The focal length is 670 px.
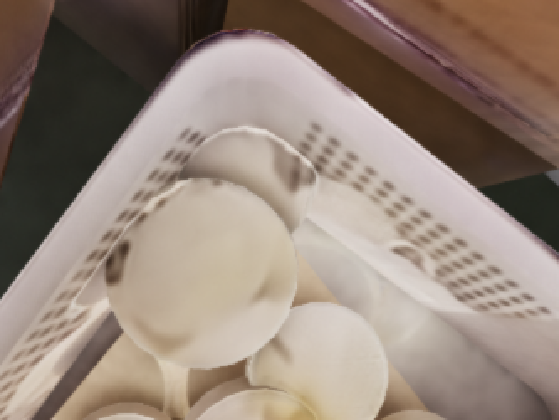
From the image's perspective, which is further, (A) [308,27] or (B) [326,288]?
(A) [308,27]

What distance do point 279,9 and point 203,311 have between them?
209mm

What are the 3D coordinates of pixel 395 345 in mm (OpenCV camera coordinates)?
(69, 80, 394)

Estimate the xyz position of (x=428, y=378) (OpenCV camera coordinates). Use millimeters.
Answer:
(89, 101, 395)

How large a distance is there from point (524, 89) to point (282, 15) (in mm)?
168

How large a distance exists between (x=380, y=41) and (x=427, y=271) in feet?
0.451

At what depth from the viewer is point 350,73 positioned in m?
0.462

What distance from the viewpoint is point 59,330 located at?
33.1cm

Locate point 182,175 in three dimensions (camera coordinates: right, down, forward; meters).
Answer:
(-0.047, -0.017, 0.332)

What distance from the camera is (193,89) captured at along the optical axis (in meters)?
0.283

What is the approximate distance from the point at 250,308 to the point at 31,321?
95 mm

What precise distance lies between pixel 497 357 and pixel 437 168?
0.158 meters

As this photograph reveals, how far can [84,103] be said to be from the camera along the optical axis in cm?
77.8

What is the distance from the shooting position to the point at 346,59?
1.458ft

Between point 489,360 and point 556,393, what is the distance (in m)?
0.042

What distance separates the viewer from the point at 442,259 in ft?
1.067

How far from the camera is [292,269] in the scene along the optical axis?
319 millimetres

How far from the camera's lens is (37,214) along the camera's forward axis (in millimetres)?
762

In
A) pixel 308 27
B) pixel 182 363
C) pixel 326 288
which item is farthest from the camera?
pixel 308 27

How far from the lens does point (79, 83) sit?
77.9 centimetres

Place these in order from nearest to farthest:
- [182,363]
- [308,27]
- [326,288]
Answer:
[182,363] → [326,288] → [308,27]
